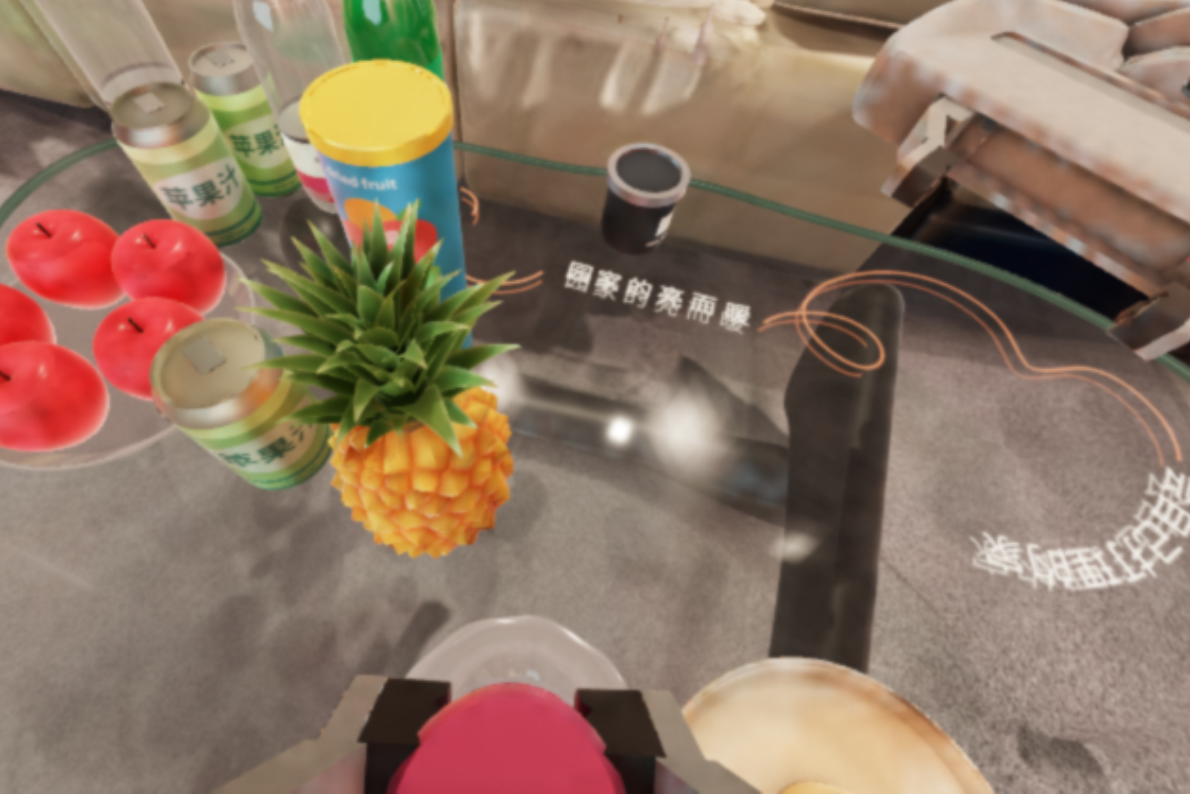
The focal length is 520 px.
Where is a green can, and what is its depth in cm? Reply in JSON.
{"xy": [216, 203], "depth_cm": 41.6}
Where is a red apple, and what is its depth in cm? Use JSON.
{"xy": [31, 397], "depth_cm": 30.6}
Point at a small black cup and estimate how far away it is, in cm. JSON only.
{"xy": [654, 178], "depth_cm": 42.9}
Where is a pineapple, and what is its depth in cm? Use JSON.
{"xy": [391, 392], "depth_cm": 20.3}
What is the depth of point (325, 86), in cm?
25.0
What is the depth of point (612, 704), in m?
0.074
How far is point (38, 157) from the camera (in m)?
1.046
